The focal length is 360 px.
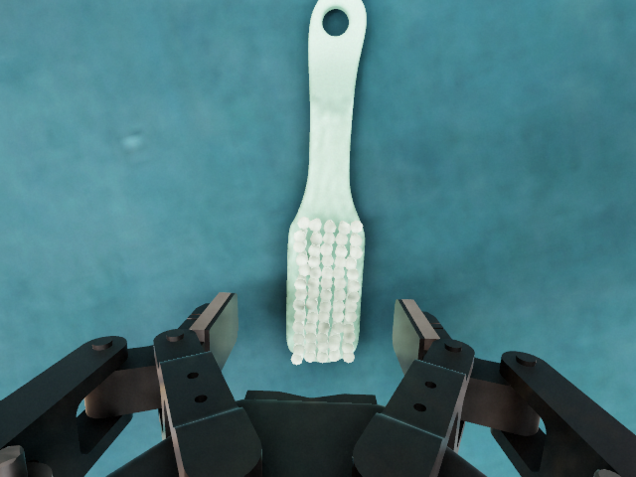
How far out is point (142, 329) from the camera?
0.588ft

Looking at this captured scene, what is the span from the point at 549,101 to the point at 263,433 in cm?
16.6

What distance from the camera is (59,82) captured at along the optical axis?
15.7cm

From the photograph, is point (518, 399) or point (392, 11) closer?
point (518, 399)

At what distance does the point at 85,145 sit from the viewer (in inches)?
6.37

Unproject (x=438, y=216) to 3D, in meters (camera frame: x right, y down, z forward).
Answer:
(0.055, -0.010, 0.163)

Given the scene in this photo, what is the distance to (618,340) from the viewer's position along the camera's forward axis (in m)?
0.172

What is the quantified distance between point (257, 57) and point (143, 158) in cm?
6.8

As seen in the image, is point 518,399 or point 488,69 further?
point 488,69

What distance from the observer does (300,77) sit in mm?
153

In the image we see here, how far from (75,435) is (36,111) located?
145mm

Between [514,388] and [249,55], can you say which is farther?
[249,55]

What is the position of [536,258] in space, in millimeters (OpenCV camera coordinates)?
(101, 9, 165)

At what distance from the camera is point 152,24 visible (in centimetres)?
15.1

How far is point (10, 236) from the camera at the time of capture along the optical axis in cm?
17.2

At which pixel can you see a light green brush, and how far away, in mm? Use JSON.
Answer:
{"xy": [316, 275], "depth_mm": 150}

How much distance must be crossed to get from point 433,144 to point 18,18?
186 mm

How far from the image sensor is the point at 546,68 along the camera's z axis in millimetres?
149
